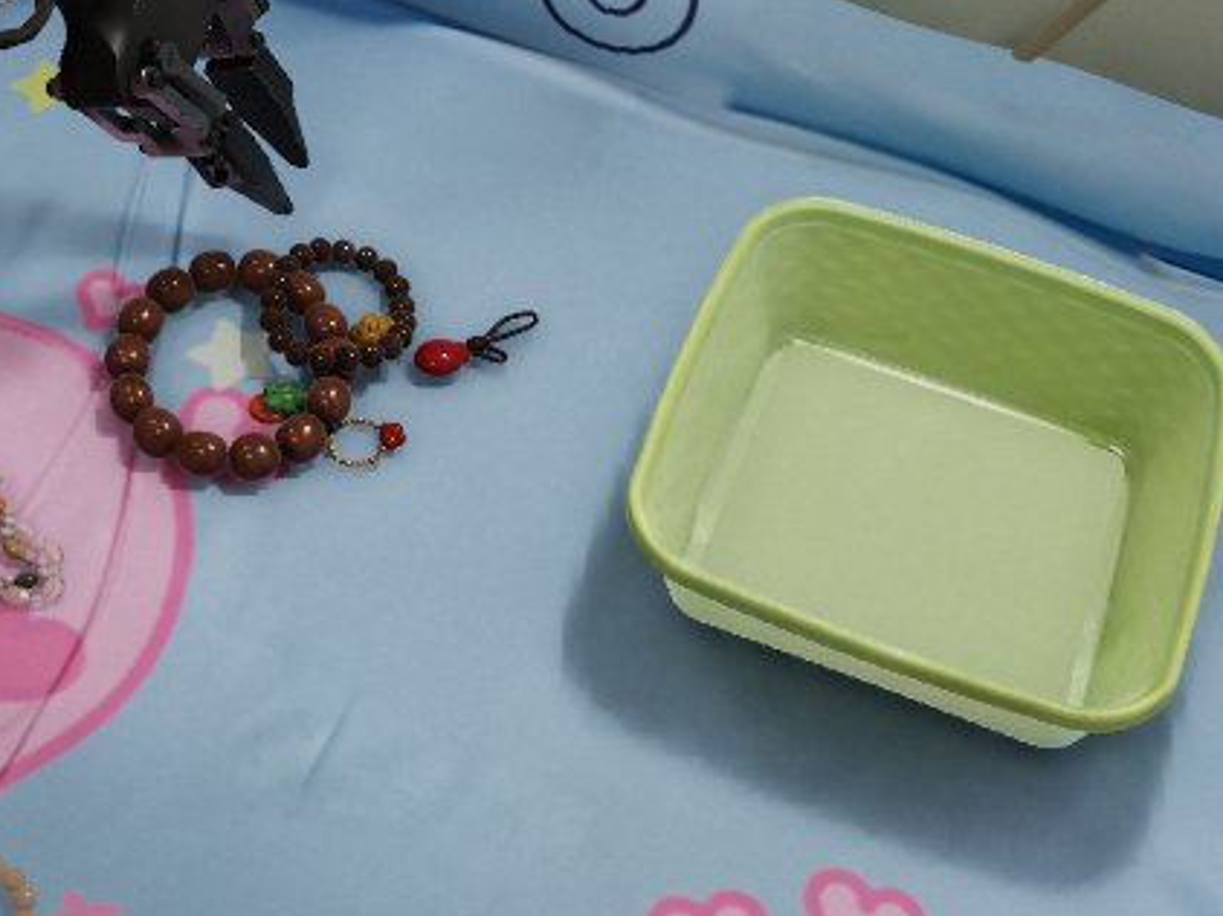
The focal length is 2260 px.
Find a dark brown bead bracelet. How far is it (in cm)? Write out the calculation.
Pixel: (288, 262)
Endpoints: (260, 305), (414, 305)
Apparent size = 414 - 260 = 154 px
Actual size: about 5.8 cm
Depth = focal length * actual size / apparent size = 2260 * 5.8 / 154 = 85.1 cm
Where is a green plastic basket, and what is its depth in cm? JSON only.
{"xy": [905, 424], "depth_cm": 83.0}
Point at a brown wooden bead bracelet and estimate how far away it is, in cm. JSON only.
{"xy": [323, 398], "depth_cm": 80.2}
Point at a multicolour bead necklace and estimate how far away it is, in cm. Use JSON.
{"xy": [21, 581], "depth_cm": 75.7}
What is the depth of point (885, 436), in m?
0.825
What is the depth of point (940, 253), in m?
0.829
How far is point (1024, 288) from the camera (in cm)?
82.3
